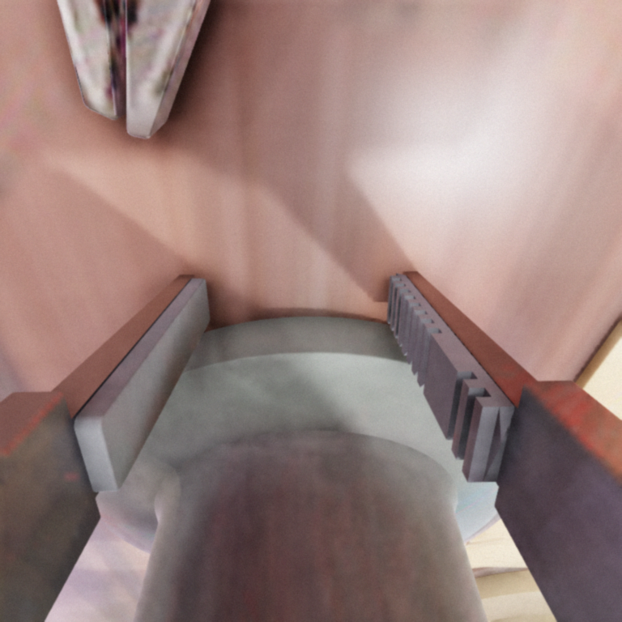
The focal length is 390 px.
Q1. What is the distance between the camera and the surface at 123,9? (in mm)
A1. 59mm

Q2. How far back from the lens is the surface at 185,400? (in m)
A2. 0.101m

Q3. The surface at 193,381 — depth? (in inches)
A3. 3.9in

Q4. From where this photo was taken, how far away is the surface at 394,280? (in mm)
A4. 93mm

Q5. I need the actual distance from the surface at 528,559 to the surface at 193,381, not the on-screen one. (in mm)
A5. 77mm

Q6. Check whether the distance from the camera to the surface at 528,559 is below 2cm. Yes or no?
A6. No

